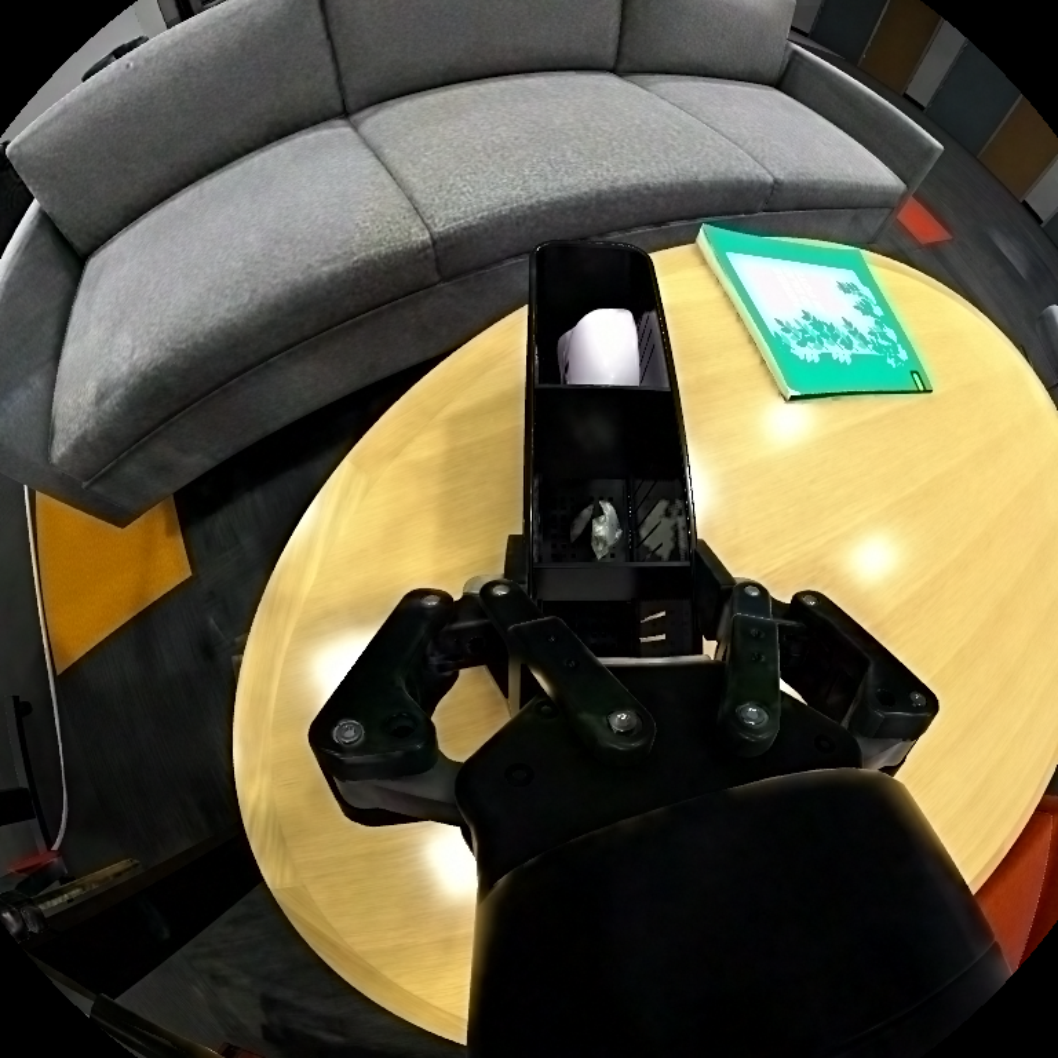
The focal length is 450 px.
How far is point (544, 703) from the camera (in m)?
0.086
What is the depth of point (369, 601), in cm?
25.9
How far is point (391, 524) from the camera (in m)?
0.273
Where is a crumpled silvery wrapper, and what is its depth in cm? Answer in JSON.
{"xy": [604, 539], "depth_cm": 25.0}
